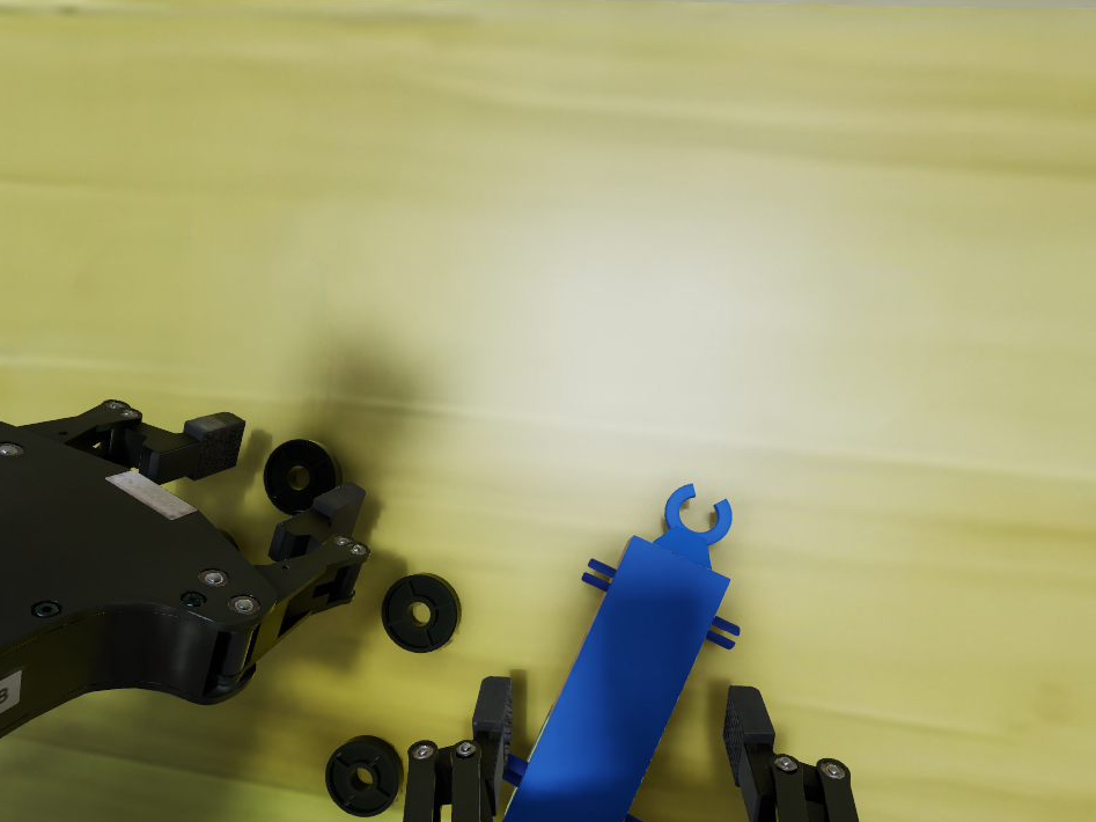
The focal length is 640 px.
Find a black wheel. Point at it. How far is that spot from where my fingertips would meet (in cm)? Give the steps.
Where the fingertips would meet: at (618, 715), depth ≈ 17.6 cm
Black wheel: at (288, 461), depth ≈ 22.2 cm
Forward = object depth − fingertip depth = 22.2 − 17.6 = 4.6 cm
Right of the fingertips ≈ -10.8 cm
Down from the fingertips ≈ -7.3 cm
Total distance = √(forward² + right² + down²) = √(4.6² + (-10.8)² + (-7.3)²) = 13.8 cm
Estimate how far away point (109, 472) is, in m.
0.157
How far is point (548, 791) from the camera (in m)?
0.180
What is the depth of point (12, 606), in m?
0.116
